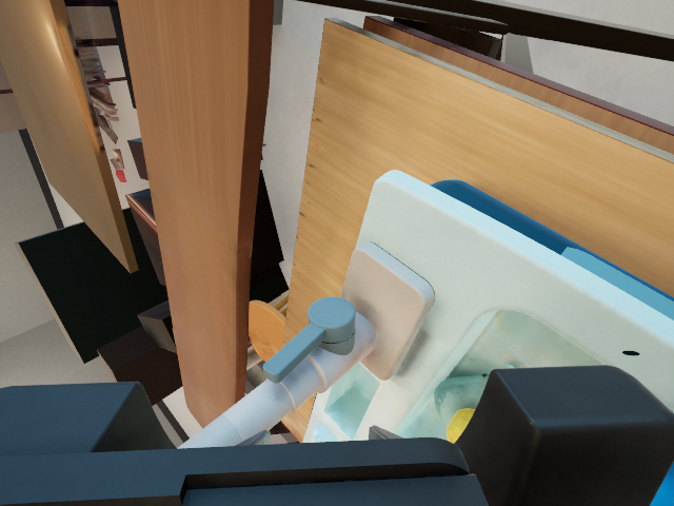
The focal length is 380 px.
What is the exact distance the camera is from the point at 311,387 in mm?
190

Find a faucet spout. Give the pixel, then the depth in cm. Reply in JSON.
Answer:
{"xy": [315, 371], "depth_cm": 19.3}

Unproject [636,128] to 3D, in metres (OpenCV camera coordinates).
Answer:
(0.144, -0.060, 0.184)

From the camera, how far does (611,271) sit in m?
0.181

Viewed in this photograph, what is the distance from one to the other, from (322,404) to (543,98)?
269 millimetres

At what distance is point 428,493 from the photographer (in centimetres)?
3.7

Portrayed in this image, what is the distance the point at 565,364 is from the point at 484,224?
4.66 inches

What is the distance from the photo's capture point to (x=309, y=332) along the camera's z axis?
0.188m

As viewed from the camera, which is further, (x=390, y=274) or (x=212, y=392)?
(x=212, y=392)

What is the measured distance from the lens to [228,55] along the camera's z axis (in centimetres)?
20.5

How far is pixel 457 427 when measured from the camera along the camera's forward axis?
24.1 centimetres

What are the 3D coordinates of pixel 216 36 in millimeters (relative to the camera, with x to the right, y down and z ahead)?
(-65, -116, 205)

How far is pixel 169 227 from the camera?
0.372 metres

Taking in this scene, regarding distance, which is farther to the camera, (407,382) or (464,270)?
(407,382)

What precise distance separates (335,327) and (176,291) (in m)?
0.309

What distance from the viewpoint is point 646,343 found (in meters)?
0.131

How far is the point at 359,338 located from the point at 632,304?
0.401ft

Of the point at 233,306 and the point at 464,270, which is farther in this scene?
the point at 233,306
